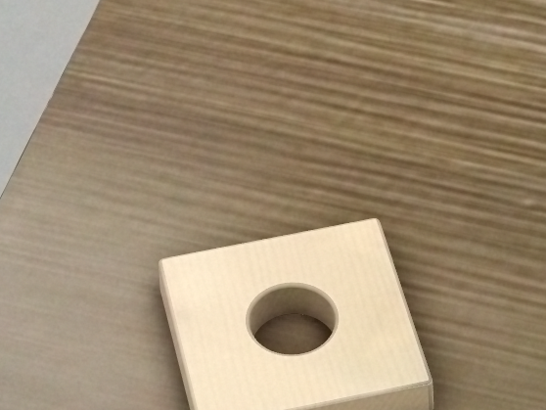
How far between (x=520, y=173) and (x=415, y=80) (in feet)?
0.114

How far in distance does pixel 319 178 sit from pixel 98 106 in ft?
0.174

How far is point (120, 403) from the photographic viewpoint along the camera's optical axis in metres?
0.459

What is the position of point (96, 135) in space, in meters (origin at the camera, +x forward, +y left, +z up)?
(0.506, 0.038, 0.015)

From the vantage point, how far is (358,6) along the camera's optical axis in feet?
1.737

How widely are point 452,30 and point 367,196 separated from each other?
5.2cm

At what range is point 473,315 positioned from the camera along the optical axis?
1.546 ft

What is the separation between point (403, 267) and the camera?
1.574 ft

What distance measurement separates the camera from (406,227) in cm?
48.7

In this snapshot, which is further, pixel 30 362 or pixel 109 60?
pixel 109 60

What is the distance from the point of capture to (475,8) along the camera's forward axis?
52.8 centimetres

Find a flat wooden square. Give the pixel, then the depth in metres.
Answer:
(337, 269), 0.468 metres

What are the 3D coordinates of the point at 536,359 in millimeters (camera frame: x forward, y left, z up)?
(464, -52, -31)

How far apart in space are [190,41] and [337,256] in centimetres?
7.8

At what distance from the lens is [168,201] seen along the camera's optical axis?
0.493m

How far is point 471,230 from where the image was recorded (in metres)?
0.486

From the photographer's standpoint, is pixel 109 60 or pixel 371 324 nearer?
pixel 371 324

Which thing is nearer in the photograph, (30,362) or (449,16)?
(30,362)
